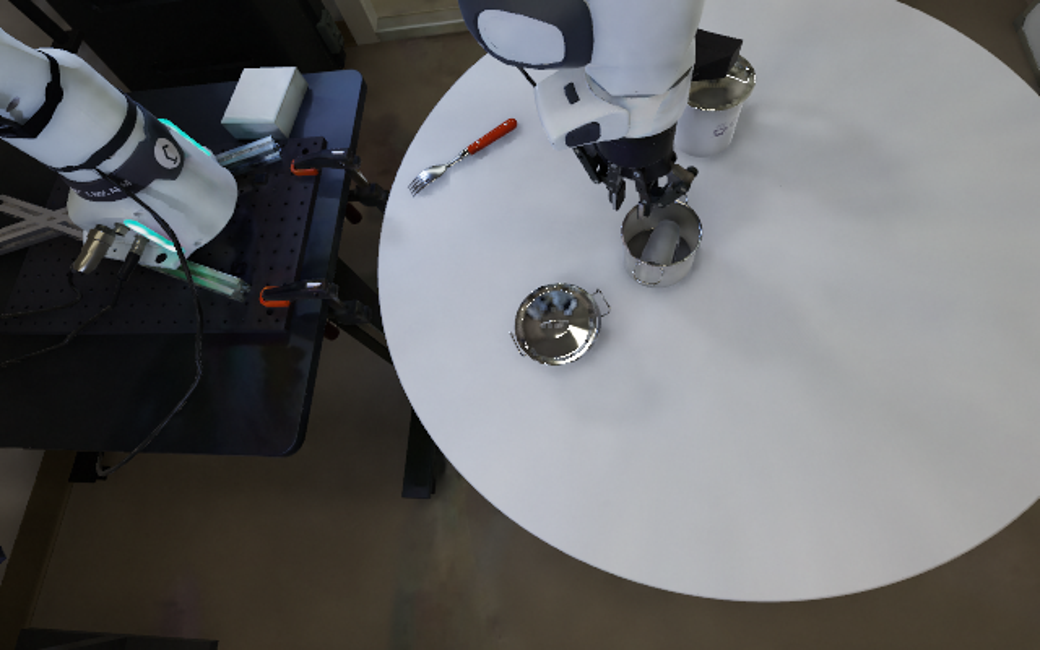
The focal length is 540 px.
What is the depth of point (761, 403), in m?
0.62
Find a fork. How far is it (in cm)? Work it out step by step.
Pixel: (491, 137)
Opposite edges: (409, 189), (514, 119)
Span in the image = sqrt((514 - 409)^2 + (189 - 119)^2) = 126 px
Physical span: about 18.9 cm
Distance from the camera = focal length * physical span / span in the image = 540 * 18.9 / 126 = 81.0 cm
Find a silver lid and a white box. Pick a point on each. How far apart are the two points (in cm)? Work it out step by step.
Silver lid: at (564, 316), depth: about 64.4 cm
White box: at (278, 93), depth: about 81.2 cm
Gap in the image plane: about 53.7 cm
Depth gap = 81.2 - 64.4 = 16.8 cm
Straight-line distance = sqrt(gap in the image plane^2 + depth gap^2) = sqrt(53.7^2 + 16.8^2) = 56.3 cm
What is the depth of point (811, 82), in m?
0.76
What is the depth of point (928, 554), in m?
0.54
